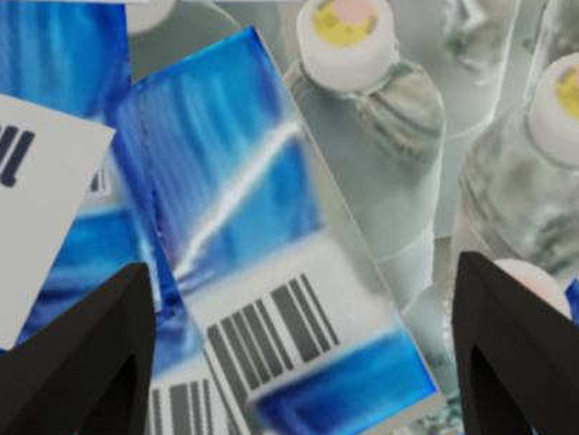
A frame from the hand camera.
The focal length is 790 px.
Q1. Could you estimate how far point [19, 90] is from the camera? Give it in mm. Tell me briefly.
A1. Looking through the camera, point [19, 90] is about 214 mm away.

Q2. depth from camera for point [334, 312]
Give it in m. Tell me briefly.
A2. Along the camera's viewing axis, point [334, 312] is 0.182 m out.

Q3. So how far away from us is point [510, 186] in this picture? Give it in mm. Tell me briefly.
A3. Point [510, 186] has a depth from the camera of 234 mm.

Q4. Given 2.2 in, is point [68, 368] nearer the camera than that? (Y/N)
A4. N.

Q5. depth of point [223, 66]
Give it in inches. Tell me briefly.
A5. From the viewpoint of this photo, point [223, 66] is 8.3 in away.

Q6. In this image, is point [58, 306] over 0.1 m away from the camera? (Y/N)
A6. Y.

